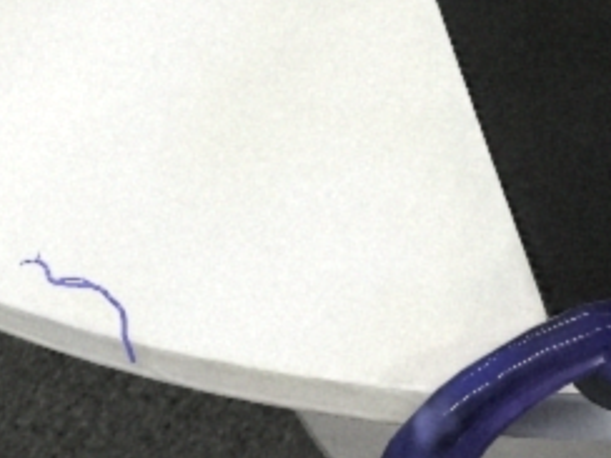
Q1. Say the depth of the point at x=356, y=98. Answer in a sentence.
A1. The camera is 539 mm from the point at x=356, y=98.

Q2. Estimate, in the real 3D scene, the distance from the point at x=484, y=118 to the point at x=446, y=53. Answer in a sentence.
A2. It's about 34 mm.

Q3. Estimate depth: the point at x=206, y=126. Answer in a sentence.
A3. I'd say 546 mm.

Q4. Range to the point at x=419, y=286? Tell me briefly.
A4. Maybe 489 mm.

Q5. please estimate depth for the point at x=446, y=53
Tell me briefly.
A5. 543 mm, roughly.

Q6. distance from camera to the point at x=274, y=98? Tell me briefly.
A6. 547 mm or so.

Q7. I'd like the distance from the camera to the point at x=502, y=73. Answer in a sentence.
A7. The camera is 530 mm from the point at x=502, y=73.

